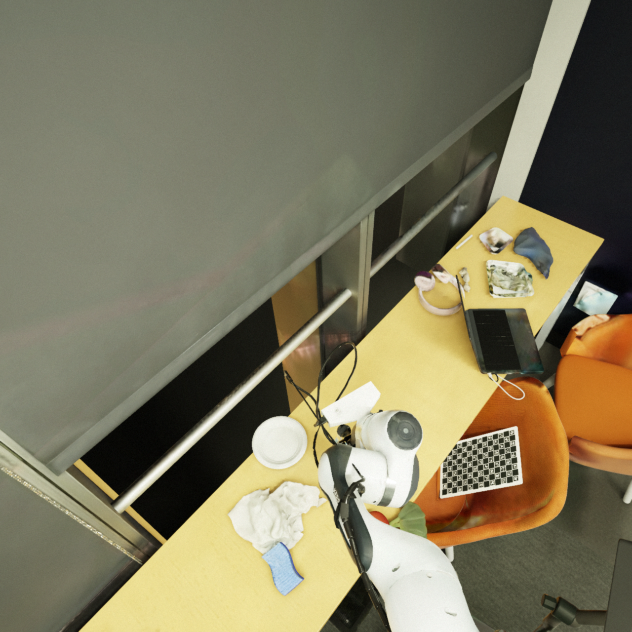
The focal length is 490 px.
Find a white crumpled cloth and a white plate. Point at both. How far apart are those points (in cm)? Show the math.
White crumpled cloth: pixel (254, 513), depth ≈ 136.7 cm
White plate: pixel (290, 445), depth ≈ 151.7 cm
Offset across the image ≈ 17.6 cm
Depth offset = 151.7 − 136.7 = 15.0 cm
Distance = √(offset across the image² + depth offset²) = √(17.6² + 15.0²) = 23.1 cm
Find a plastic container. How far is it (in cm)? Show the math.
Location: (492, 265)
Edge pixels: (487, 279), (528, 277)
Span in pixels = √((528 − 487)² + (279 − 277)²) = 41 px
Real span ≈ 15.4 cm
Depth = focal length × real span / span in pixels = 490 × 15.4 / 41 = 184.0 cm
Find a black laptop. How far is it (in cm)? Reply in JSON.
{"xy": [511, 348], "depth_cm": 169.0}
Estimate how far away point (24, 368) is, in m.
0.765
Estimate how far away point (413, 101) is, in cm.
126.6
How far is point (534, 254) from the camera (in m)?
1.920
